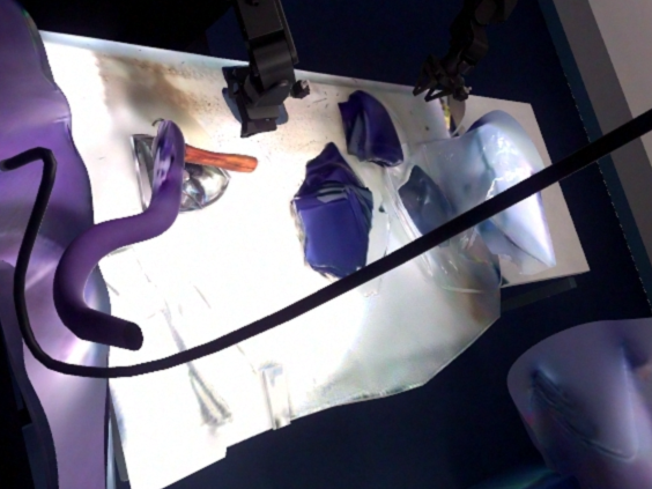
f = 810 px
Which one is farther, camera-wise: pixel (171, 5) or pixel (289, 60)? Pixel (171, 5).
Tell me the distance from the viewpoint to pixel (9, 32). 1.5 m.
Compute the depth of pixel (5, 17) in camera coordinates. 1.5 m.
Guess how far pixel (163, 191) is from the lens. 1.3 m.
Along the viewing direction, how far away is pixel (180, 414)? 1.5 m.
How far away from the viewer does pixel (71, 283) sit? 1.1 m.
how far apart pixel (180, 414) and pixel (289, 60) 0.7 m.
